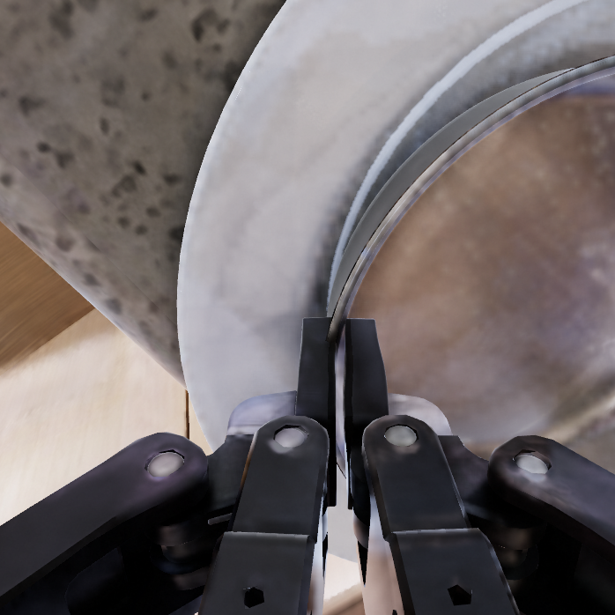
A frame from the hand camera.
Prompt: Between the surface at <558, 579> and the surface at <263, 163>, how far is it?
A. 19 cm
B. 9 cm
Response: B

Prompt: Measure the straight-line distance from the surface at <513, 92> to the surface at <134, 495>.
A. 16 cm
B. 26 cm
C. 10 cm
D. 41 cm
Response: C

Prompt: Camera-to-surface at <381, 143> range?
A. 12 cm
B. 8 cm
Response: A

